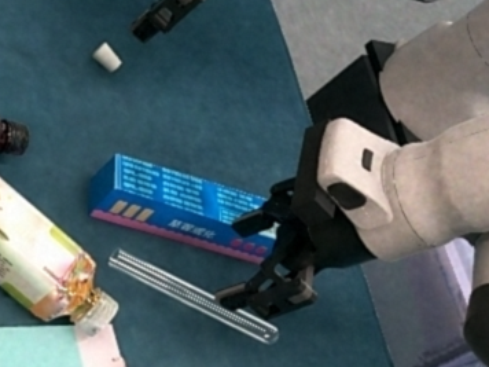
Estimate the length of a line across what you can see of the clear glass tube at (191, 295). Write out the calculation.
Physical size ≈ 19.3 cm
Edge pixels: (111, 255), (277, 338)
Size in pixels = √((277 - 111)² + (338 - 255)²) = 186 px
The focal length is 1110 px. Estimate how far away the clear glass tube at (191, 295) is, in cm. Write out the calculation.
Depth = focal length · physical size / size in pixels = 1110 · 19.3 / 186 = 115.2 cm
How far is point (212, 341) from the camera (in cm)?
110.6
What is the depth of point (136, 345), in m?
1.05
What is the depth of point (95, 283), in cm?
105.4
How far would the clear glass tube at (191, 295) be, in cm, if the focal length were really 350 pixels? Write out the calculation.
Depth = focal length · physical size / size in pixels = 350 · 19.3 / 186 = 36.3 cm
